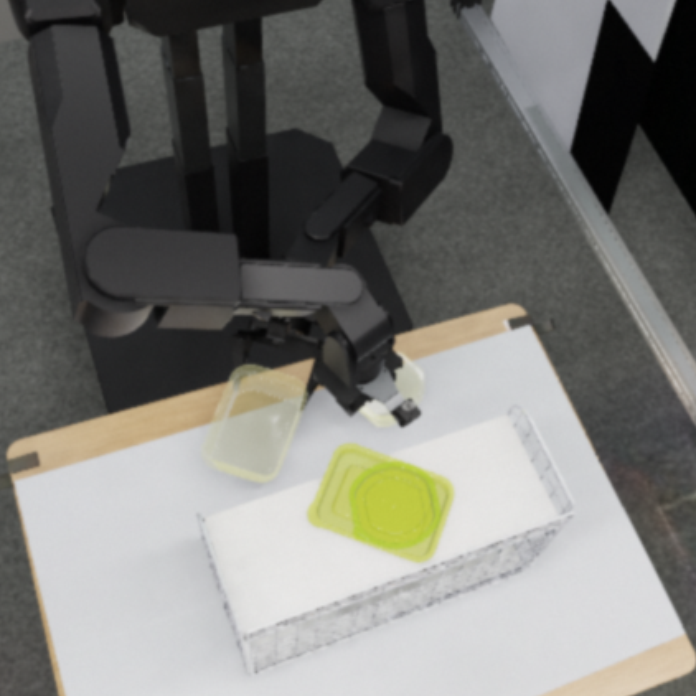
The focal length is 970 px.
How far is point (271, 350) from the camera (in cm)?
186.2
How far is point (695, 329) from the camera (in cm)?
227.3
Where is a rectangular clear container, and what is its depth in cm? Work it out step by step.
Location: (264, 408)
Endpoints: (216, 409), (293, 437)
Size in pixels = sqrt((293 - 216)**2 + (437 - 409)**2) = 82 px
Actual size ~ 11.0 cm
Depth = focal length * actual size / size in pixels = 970 * 11.0 / 82 = 130.1 cm
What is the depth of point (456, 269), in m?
2.29
